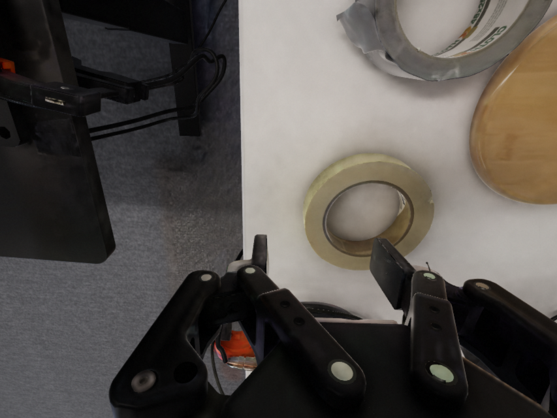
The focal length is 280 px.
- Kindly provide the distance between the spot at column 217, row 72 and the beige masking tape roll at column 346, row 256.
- Just about 27.0 centimetres.
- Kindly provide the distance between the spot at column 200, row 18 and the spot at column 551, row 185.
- Just about 91.2 centimetres.
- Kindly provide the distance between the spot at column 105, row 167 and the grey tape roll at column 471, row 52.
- Just about 115.7 centimetres.
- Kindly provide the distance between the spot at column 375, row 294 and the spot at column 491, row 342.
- Just about 23.1 centimetres.
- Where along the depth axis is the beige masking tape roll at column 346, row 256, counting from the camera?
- 28.7 centimetres.
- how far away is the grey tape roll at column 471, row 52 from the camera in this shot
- Depth: 18.5 centimetres.
